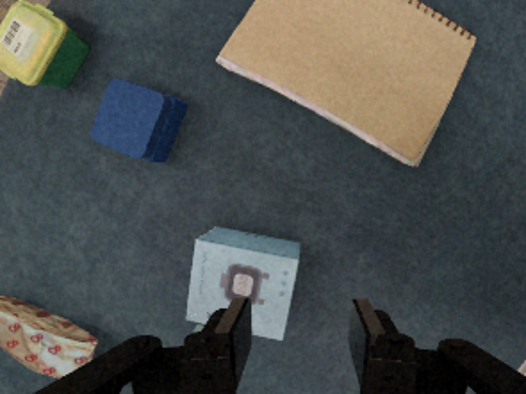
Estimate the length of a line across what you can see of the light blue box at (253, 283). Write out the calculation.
Real size: about 8.2 cm
Opposite edges: (190, 271), (292, 291)
Size in pixels = sqrt((292 - 190)^2 + (291 - 271)^2) = 104 px
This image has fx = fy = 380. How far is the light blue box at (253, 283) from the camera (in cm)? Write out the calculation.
Distance from the camera = focal length * real size / size in pixels = 380 * 8.2 / 104 = 30.0 cm
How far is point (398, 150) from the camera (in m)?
0.329
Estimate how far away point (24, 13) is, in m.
0.266
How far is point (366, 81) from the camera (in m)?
0.322
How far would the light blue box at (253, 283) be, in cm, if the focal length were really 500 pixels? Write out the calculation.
Distance from the camera = focal length * real size / size in pixels = 500 * 8.2 / 104 = 39.4 cm
